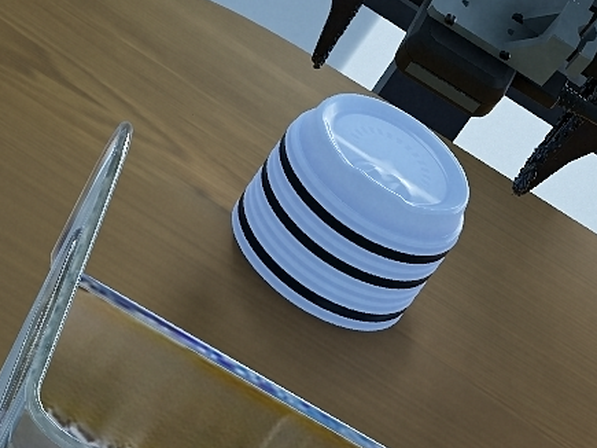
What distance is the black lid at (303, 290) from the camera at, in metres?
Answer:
About 1.54 metres
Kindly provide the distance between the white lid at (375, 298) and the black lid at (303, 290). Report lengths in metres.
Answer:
About 0.03 metres
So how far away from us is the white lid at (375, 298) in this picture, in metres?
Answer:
About 1.55 metres
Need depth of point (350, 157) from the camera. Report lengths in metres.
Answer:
About 1.54 metres
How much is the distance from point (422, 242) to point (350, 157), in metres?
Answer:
About 0.04 metres
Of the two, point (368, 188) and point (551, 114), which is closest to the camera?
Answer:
Point (368, 188)
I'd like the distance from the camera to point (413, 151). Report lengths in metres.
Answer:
About 1.57 metres
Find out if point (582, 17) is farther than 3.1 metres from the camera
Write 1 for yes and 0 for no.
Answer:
0
